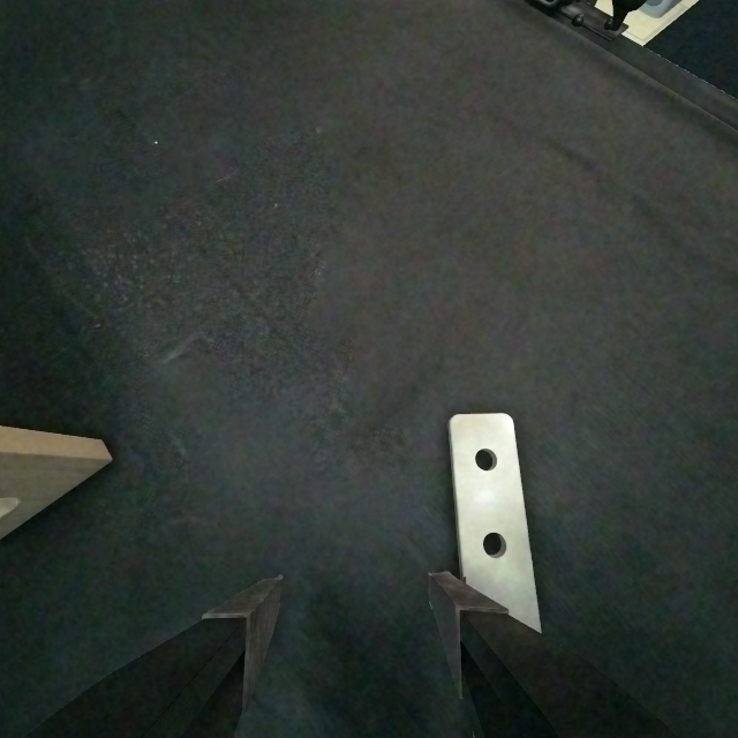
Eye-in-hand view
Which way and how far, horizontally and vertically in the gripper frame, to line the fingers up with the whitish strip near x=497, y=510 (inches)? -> The alignment correction needed for the whitish strip near x=497, y=510 in the tool frame is 2.4 in right and 0.5 in up.
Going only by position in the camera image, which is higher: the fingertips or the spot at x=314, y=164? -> In the camera image, the spot at x=314, y=164 appears higher than the fingertips.
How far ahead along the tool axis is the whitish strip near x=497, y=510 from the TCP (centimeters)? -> 2.7 cm in the pointing direction.
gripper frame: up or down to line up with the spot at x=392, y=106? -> To aim directly at the spot at x=392, y=106, the end effector must shift, in its own frame, up.
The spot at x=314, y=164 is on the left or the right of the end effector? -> The answer is left.
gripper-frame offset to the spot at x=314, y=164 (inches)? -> In the gripper frame, the offset from the fingertips to the spot at x=314, y=164 is 1.2 in left, 7.5 in up and 5.2 in forward.
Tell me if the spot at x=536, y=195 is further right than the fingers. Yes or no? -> yes
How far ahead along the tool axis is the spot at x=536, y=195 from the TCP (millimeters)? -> The spot at x=536, y=195 is 119 mm ahead.
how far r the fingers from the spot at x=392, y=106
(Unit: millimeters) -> 282 mm from the fingertips.
